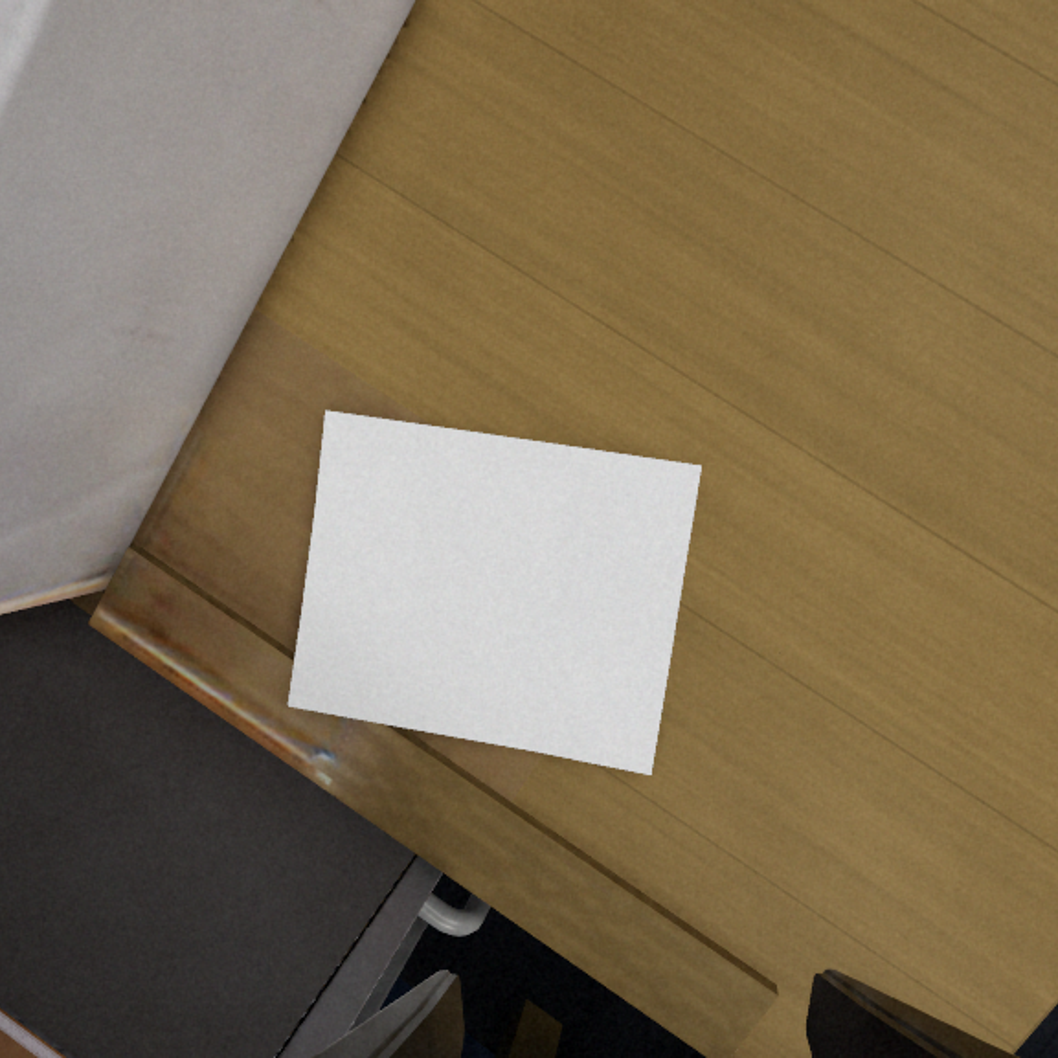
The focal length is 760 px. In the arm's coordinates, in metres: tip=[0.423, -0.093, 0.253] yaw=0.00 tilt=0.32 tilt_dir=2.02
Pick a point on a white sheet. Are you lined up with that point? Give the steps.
White sheet: at (540, 561)
Where the gripper would land: (673, 647)
Gap right in the image ≈ -0.049 m
Gap up in the image ≈ 0.031 m
Image right, in the arm's axes = (cos(yaw), sin(yaw)) = (cos(0.00), sin(0.00)) = (1.000, 0.000)
Image up, in the arm's axes = (-sin(yaw), cos(yaw)) = (0.000, 1.000)
Move = gap right × image right + gap up × image up = -0.049 × (1.000, 0.000) + 0.031 × (0.000, 1.000) = (-0.049, 0.031) m
Target = tip + move = (0.423, -0.093) + (-0.049, 0.031) = (0.374, -0.062) m
Length of the move = √((-0.049)² + 0.031²) = 0.058 m
Lined up (within 0.02 m)? 0.058 ≥ 0.02, so no
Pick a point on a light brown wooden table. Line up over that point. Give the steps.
Light brown wooden table: at (675, 959)
Where the gripper would land: (673, 647)
Gap right in the image ≈ 0.002 m
Gap up in the image ≈ -0.117 m
Image right, in the arm's axes = (cos(yaw), sin(yaw)) = (cos(0.00), sin(0.00)) = (1.000, 0.000)
Image up, in the arm's axes = (-sin(yaw), cos(yaw)) = (0.000, 1.000)
Move = gap right × image right + gap up × image up = 0.002 × (1.000, 0.000) + (-0.117) × (0.000, 1.000) = (0.002, -0.117) m
Target = tip + move = (0.423, -0.093) + (0.002, -0.117) = (0.425, -0.210) m
Length of the move = √(0.002² + (-0.117)²) = 0.117 m
Lined up already (within 0.02 m)? 0.117 ≥ 0.02, so no
